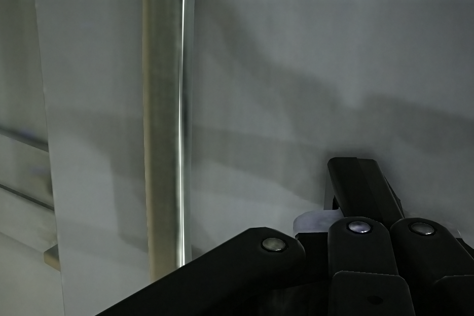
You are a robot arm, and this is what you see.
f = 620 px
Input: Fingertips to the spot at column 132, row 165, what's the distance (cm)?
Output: Close to 8.4 centimeters.
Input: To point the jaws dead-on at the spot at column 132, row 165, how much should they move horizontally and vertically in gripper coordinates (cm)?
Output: Move 6.7 centimeters left and 1.5 centimeters down.
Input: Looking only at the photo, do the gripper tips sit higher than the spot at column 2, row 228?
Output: Yes.
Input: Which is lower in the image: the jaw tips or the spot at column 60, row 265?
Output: The spot at column 60, row 265 is lower in the image.
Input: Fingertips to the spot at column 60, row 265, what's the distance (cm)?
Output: Close to 14.8 centimeters.
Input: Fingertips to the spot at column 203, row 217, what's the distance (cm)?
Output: Close to 5.9 centimeters.
